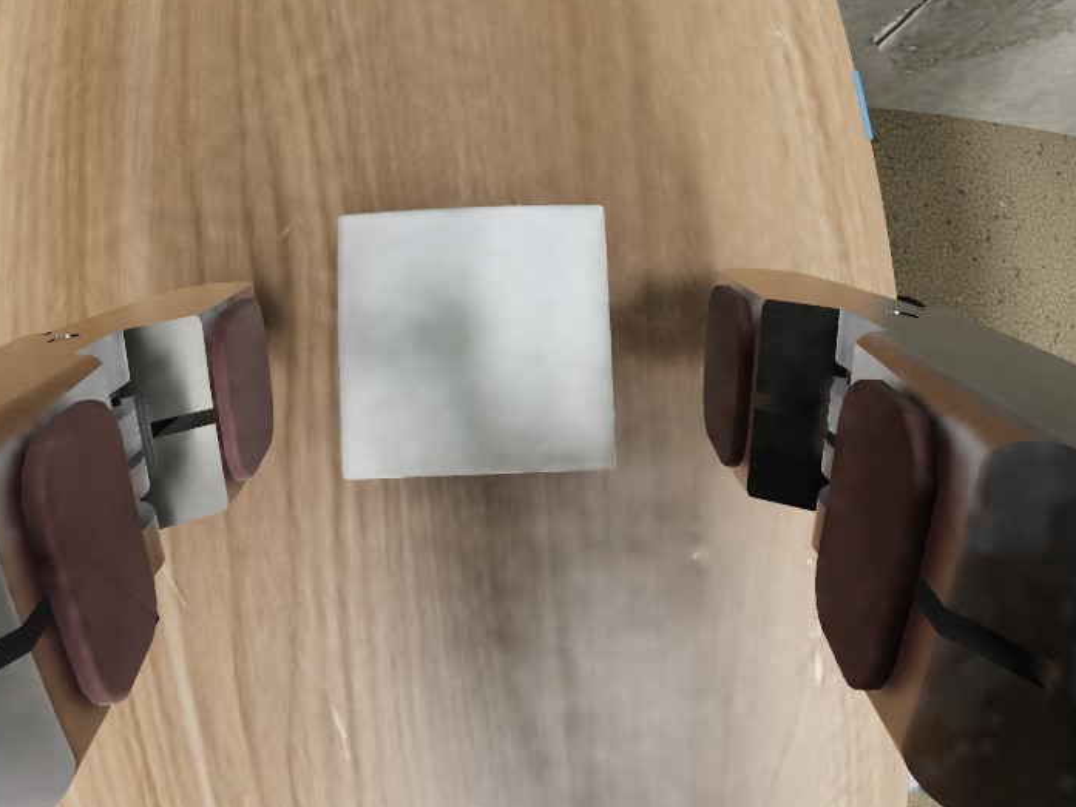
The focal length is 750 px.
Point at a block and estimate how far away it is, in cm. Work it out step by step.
Position in the image: (502, 304)
Opposite edges: (338, 346), (611, 335)
Apparent size = sqrt((611 - 338)^2 + (346 - 335)^2) = 273 px
Real size ≈ 5.3 cm
Depth = focal length * real size / apparent size = 750 * 5.3 / 273 = 14.6 cm
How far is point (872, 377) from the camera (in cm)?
7.2
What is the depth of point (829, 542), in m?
0.080
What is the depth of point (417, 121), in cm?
18.8
